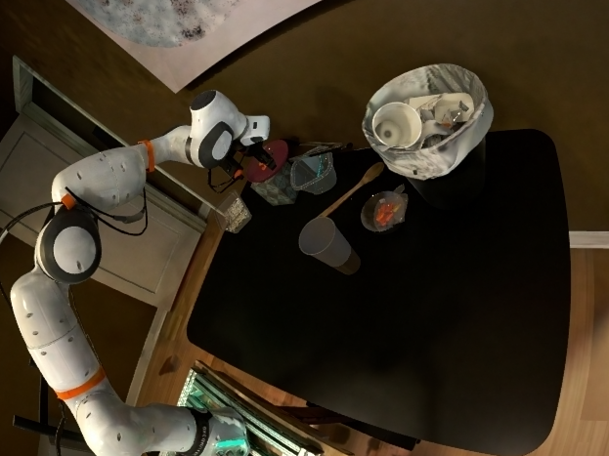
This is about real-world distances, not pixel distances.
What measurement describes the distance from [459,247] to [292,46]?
0.662 m

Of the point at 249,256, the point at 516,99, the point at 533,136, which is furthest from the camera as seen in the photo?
the point at 249,256

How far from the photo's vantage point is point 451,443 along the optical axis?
1.420 feet

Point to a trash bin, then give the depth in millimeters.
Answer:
(457, 179), 571 millimeters

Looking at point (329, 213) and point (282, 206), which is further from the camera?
point (282, 206)

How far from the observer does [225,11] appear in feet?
1.926

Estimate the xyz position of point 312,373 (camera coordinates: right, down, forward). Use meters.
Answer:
(0.020, 0.366, 0.698)

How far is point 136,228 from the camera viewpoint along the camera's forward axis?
231.8 cm

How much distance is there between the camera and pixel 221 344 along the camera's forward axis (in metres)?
0.933

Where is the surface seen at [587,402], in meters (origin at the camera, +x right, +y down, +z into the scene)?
(1.074, 0.662, 0.638)

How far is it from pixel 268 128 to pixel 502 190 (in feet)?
1.995

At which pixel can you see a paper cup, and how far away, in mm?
[401, 117], 547 mm

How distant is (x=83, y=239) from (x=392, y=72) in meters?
0.763

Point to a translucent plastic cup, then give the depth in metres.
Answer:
(323, 230), 0.742 metres

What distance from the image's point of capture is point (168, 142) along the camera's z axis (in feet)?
2.147

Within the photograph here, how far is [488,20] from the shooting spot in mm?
449

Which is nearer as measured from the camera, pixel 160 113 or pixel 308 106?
pixel 308 106

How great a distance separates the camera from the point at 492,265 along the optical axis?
1.868 feet

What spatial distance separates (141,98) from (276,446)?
1334 millimetres

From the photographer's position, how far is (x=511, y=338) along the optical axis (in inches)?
18.56
